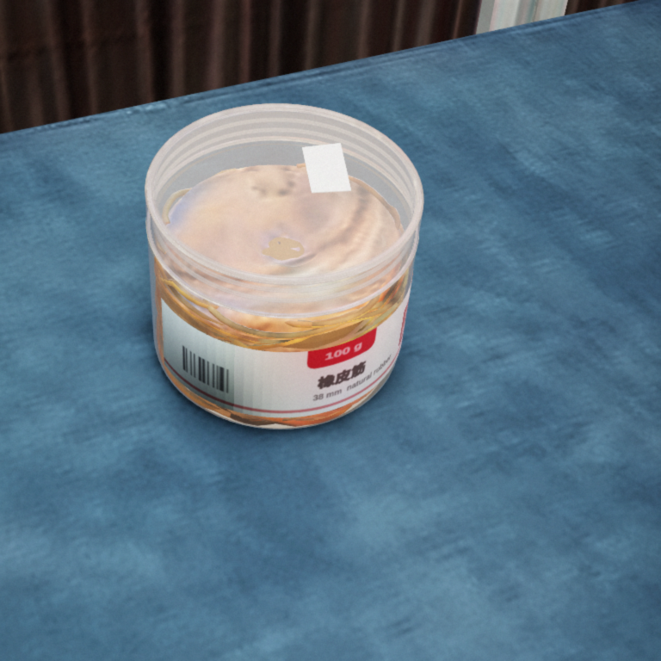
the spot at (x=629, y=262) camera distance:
44.8cm
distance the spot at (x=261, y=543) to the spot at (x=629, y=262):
18.5cm
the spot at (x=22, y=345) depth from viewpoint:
39.8cm
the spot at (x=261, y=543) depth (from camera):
35.1cm
